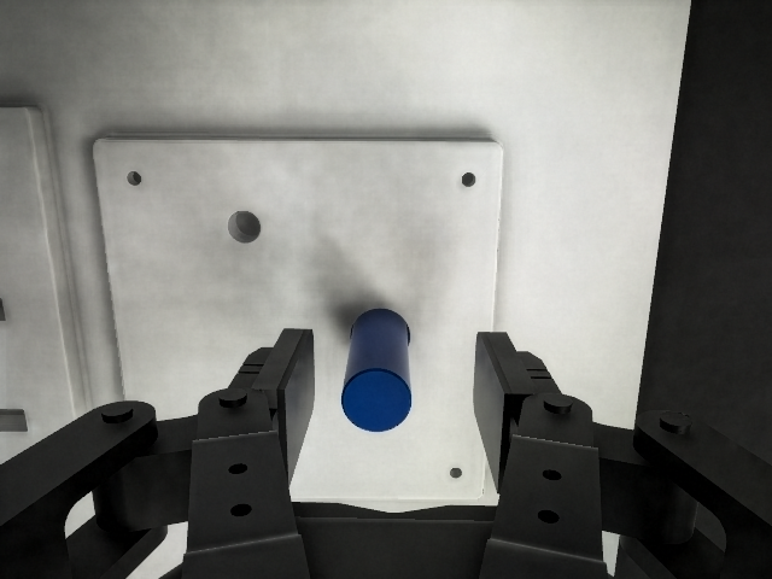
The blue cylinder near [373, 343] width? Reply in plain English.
To fit around the blue cylinder near [373, 343], the fingers should spread 1.5 centimeters.

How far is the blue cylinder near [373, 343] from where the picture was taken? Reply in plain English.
From the viewpoint of this photo, the blue cylinder near [373, 343] is 15.5 centimeters away.

